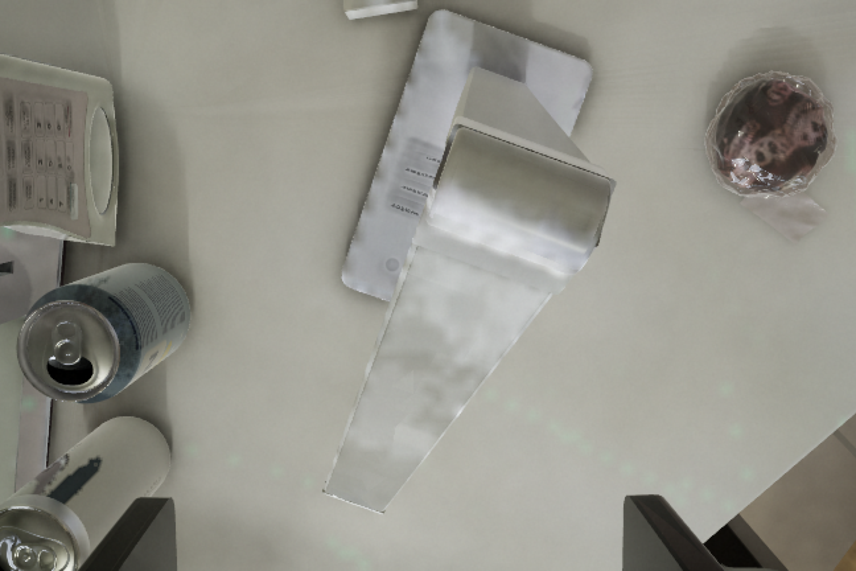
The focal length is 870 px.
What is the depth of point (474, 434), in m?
0.58
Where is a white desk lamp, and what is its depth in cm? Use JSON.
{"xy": [463, 216], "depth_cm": 17.0}
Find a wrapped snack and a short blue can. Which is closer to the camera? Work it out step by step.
Wrapped snack: pixel (770, 113), depth ≈ 50.2 cm
Short blue can: pixel (62, 340), depth ≈ 45.2 cm
Comparison: 45.2 < 50.2
Closer: short blue can
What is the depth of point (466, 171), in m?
0.17
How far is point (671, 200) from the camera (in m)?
0.55
